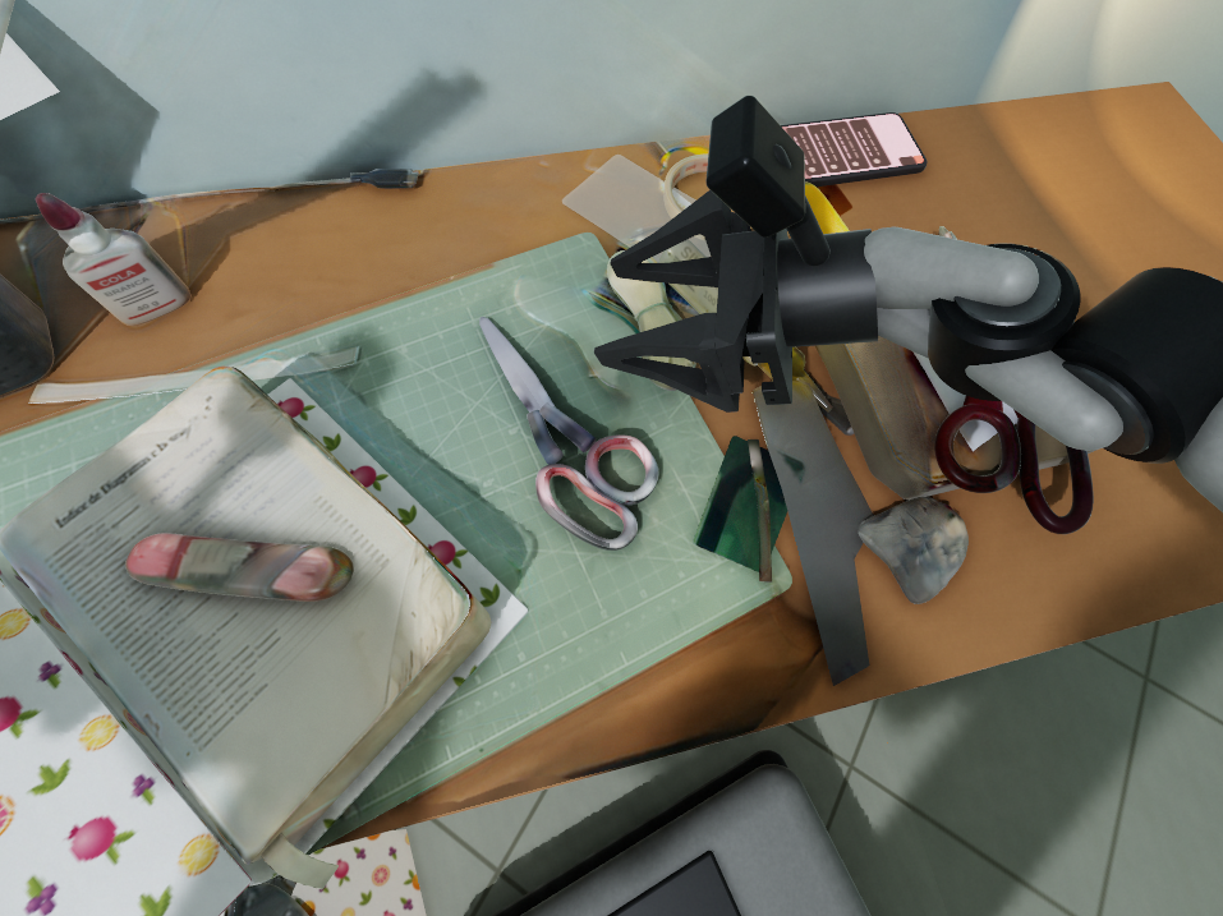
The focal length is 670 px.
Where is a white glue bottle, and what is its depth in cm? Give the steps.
Pixel: (114, 272)
Opposite edges: (73, 228), (170, 312)
Size in pixels = sqrt((170 - 73)^2 + (312 - 228)^2) = 128 px
Actual size ≈ 8.5 cm
Depth = focal length * actual size / size in pixels = 670 * 8.5 / 128 = 44.5 cm
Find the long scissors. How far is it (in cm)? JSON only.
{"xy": [1015, 455], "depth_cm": 40.4}
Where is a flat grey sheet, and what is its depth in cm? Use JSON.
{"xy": [801, 459], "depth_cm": 44.0}
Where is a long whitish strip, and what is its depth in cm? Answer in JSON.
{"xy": [166, 381], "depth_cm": 43.9}
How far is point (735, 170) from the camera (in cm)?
25.7
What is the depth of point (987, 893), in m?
0.931
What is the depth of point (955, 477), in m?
0.394
